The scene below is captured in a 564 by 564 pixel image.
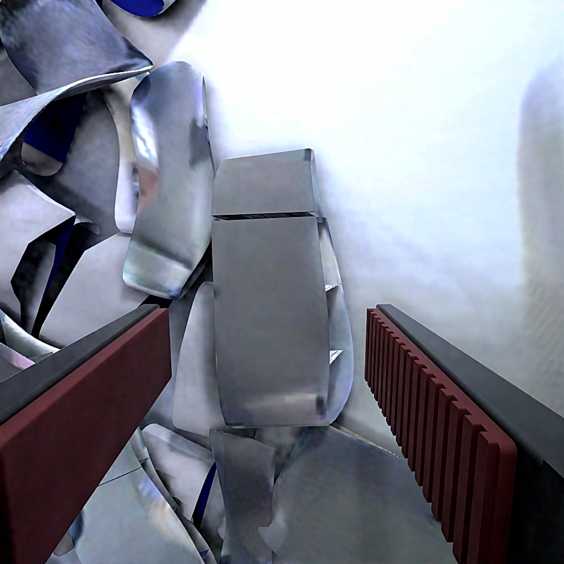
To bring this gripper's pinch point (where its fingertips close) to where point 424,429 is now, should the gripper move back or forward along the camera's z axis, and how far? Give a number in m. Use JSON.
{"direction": "back", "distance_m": 0.050}

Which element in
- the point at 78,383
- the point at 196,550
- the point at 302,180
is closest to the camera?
the point at 78,383

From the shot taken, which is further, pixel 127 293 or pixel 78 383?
pixel 127 293

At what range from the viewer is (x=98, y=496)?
134 millimetres

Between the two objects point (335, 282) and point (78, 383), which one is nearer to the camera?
point (78, 383)

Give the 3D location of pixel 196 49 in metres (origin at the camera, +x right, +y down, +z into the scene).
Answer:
(-0.032, -0.086, 0.146)

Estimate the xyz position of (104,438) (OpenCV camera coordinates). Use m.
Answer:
(-0.033, 0.029, 0.073)

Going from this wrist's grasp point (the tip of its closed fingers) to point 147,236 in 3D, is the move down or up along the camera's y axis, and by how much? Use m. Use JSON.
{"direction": "up", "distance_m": 0.032}

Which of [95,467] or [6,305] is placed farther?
[6,305]

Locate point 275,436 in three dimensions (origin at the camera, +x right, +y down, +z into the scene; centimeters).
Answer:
(-0.3, 6.0, 15.3)

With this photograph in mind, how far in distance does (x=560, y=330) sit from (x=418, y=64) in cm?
9.8

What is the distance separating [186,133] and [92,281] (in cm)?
6.0

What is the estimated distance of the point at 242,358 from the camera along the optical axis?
123 mm

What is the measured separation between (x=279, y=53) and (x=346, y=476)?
146 mm

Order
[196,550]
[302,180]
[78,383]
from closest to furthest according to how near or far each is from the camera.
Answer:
[78,383] → [302,180] → [196,550]

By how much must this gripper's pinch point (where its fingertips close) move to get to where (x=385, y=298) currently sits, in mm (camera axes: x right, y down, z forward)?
(41, -12, 21)

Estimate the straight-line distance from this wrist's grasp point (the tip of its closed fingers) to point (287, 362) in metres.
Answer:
0.011

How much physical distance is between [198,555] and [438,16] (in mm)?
201

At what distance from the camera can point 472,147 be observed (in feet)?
0.422

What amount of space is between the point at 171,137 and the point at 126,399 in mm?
89

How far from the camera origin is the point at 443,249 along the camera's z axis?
0.134m

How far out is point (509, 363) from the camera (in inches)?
5.20

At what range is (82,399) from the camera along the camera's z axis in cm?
6.5

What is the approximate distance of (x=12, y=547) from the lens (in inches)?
1.90

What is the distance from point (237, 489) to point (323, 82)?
143mm

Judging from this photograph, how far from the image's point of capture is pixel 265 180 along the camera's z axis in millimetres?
122

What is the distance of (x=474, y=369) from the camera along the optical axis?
0.218 feet
